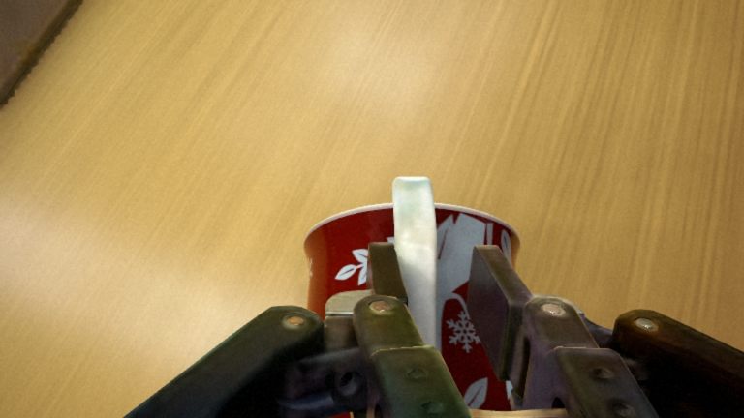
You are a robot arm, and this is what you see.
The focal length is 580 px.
whats the distance to pixel (646,96) from the gripper fingers
A: 25.7 centimetres B: 12.5 centimetres C: 6.1 centimetres D: 52.9 centimetres
A

Looking at the image, is pixel (433,149) situated on the gripper's left or right?
A: right B: left
A

how much left or right till im lined up with pixel (622,273)
A: 12.2 centimetres right B: 12.2 centimetres left
A

